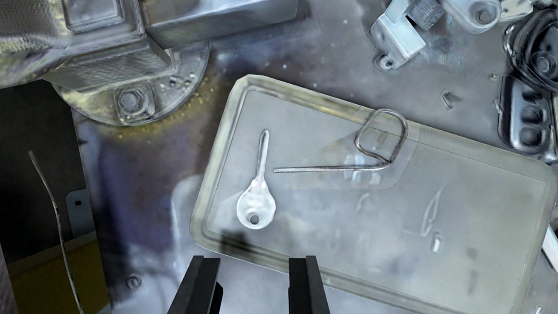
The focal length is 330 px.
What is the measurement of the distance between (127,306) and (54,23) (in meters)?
0.171

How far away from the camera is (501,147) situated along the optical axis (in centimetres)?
22.1

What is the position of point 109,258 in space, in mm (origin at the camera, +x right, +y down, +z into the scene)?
(-111, 66, 215)

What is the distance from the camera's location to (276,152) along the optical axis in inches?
7.16

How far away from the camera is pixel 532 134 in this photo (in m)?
0.222

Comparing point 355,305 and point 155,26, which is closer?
point 155,26

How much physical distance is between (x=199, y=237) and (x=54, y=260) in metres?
0.627

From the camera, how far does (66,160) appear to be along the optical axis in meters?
1.205

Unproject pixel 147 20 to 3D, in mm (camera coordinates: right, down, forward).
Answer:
(-67, -69, 166)

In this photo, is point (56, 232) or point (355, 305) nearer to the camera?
point (355, 305)

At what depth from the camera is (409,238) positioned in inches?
7.21

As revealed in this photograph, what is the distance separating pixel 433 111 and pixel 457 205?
0.225 ft

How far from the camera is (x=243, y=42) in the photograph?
21.9 cm

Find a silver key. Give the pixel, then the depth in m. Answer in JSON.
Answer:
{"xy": [255, 197], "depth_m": 0.179}

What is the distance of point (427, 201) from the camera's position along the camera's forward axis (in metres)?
0.183

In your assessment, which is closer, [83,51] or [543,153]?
[83,51]

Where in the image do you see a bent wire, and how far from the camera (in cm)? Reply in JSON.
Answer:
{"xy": [379, 157], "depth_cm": 17.9}

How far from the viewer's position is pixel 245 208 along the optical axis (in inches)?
7.03

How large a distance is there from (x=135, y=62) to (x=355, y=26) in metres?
0.140
